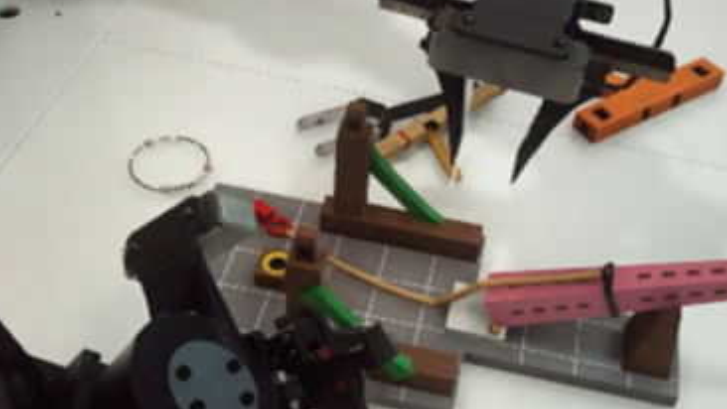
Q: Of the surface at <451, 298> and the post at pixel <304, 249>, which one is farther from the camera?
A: The surface at <451, 298>
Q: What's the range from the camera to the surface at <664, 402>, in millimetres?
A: 578 mm
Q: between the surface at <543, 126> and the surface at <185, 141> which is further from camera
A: The surface at <185, 141>
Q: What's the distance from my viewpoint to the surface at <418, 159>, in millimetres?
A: 725 mm
